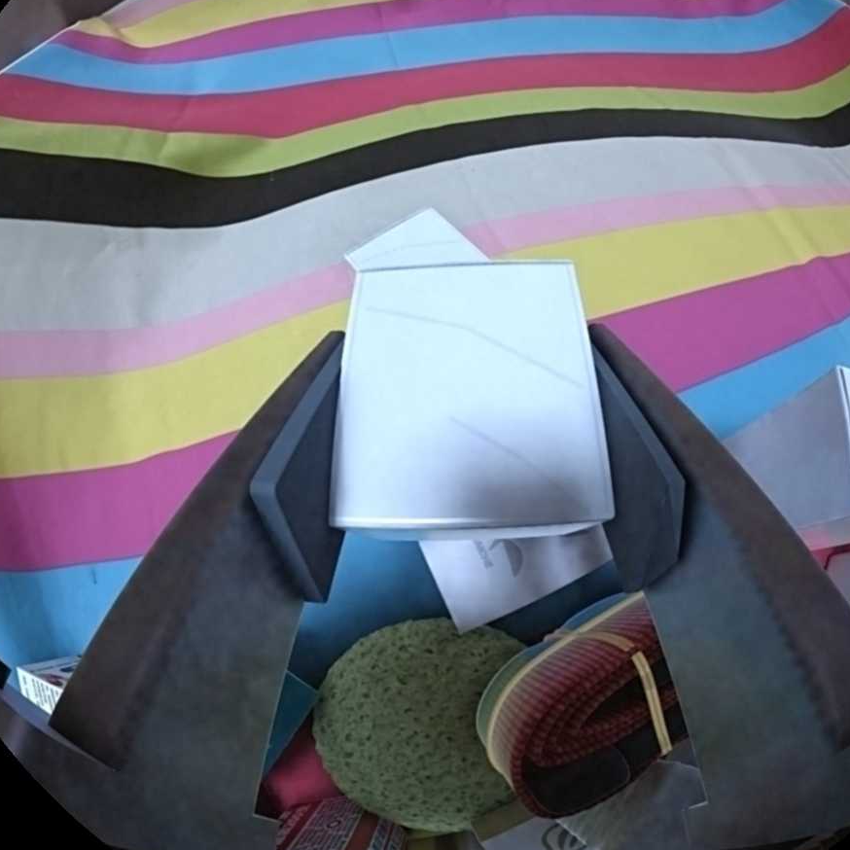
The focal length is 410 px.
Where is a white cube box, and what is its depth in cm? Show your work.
Position in the image: (513, 436)
Edges: (337, 405), (600, 395)
Size in pixels = √((600 - 337)² + (405 - 395)²) = 263 px
True size ≈ 3.9 cm
Distance from the camera = focal length × true size / size in pixels = 410 × 3.9 / 263 = 6.1 cm
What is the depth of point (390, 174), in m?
0.213
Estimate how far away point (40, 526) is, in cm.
10.1
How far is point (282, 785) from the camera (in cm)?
8.5
